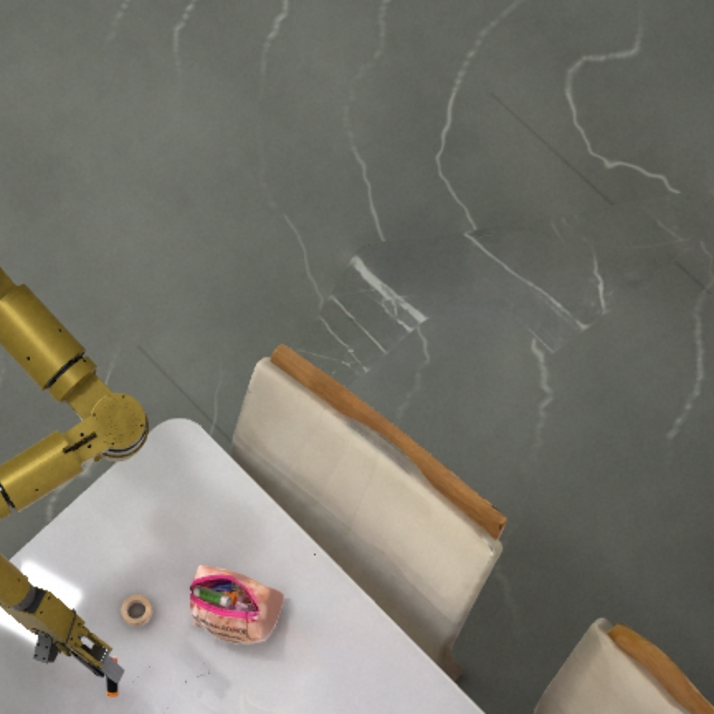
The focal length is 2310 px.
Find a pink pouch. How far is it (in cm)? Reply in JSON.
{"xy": [228, 628], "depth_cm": 331.3}
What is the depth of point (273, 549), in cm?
342.2
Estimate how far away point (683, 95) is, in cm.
443.1
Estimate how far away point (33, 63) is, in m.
4.60
